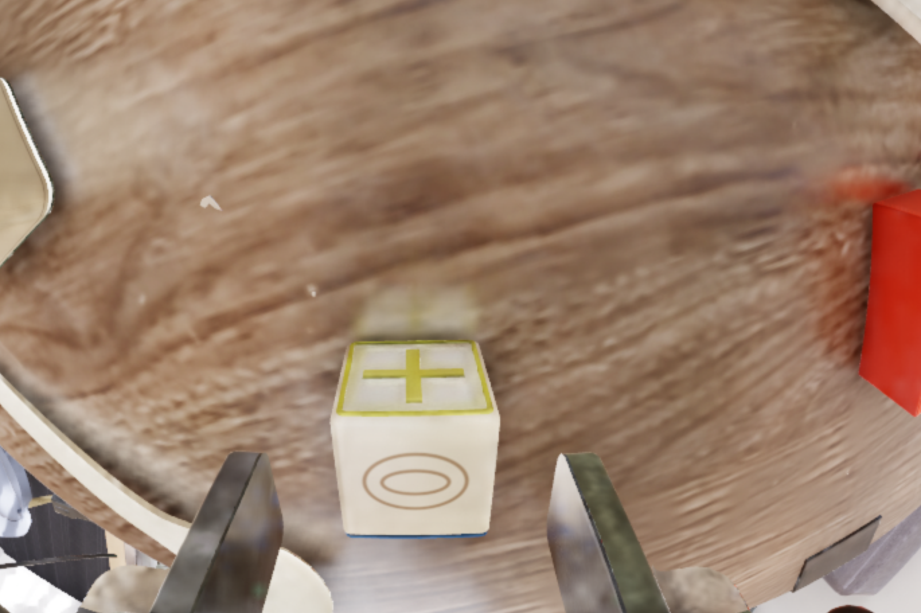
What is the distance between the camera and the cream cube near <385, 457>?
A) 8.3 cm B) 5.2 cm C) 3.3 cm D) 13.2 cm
A) 8.3 cm

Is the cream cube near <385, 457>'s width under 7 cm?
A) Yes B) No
A) Yes

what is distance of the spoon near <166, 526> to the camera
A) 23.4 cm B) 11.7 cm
B) 11.7 cm

